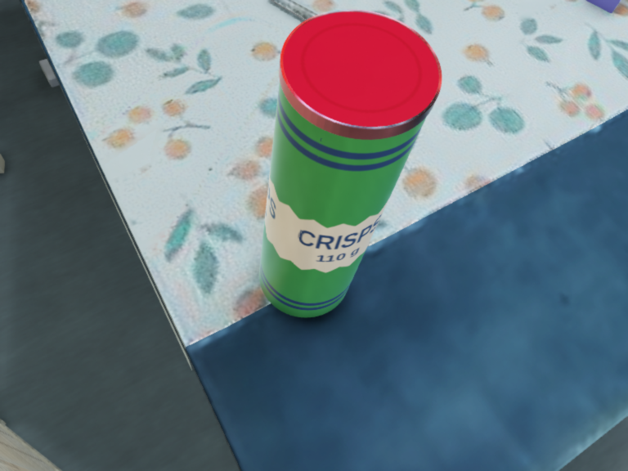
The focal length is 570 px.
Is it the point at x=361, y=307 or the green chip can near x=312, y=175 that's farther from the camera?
point at x=361, y=307
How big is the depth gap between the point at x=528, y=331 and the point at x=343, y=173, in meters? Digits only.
0.164
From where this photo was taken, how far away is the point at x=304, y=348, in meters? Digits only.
0.385
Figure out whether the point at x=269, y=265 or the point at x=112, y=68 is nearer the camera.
point at x=269, y=265
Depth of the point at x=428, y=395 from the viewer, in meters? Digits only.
0.378
